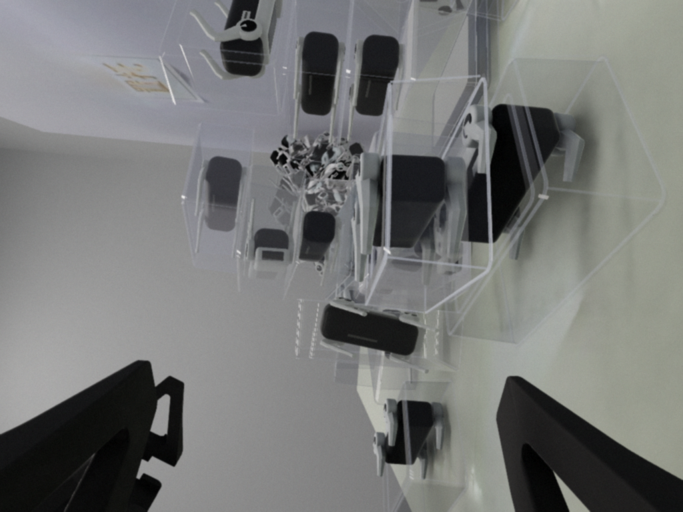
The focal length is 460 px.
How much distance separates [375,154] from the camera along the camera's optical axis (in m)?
0.265

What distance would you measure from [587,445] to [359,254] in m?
0.258

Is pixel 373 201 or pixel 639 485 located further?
pixel 373 201

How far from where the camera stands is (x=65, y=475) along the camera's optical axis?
7.5 centimetres

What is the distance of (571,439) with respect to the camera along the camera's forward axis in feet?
0.260

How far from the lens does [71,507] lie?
8.8cm

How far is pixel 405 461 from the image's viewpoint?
1.747 feet

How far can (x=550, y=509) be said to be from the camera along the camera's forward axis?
0.300 ft

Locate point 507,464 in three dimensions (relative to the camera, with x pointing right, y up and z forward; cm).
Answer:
(3.8, -4.7, 10.5)

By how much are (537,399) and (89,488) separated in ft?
0.297

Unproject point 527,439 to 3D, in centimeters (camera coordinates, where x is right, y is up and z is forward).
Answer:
(3.8, -3.8, 9.5)

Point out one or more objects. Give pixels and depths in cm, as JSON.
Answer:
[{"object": "dog tray", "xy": [418, 473], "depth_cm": 40.9}]

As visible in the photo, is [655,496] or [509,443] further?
[509,443]

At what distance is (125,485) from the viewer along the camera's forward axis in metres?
0.096

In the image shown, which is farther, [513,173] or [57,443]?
[513,173]

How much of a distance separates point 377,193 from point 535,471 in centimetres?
18.2

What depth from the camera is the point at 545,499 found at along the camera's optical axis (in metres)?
0.093
